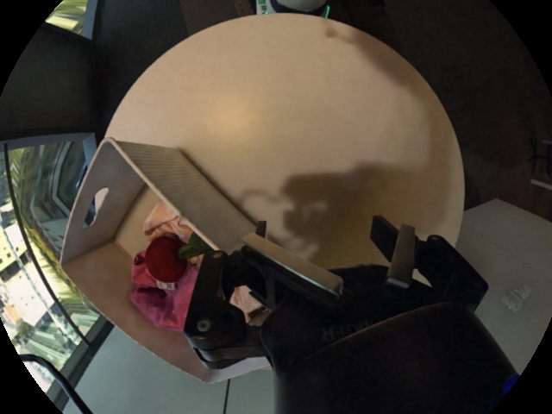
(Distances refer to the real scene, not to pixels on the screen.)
| measured distance pixel (285, 271) to pixel (296, 39) | 35.9 cm |
| pixel (296, 39) camera range | 26.3 cm |
| pixel (438, 142) z-depth | 31.8 cm |
| distance from camera to pixel (226, 203) | 32.6 cm |
| sensor-to-pixel (278, 235) distance | 36.8 cm |
| nearer of pixel (384, 258) and pixel (285, 271) | pixel (285, 271) |
| pixel (290, 265) camera distance | 8.3 cm |
| range pixel (438, 142) to pixel (278, 235) | 38.7 cm |
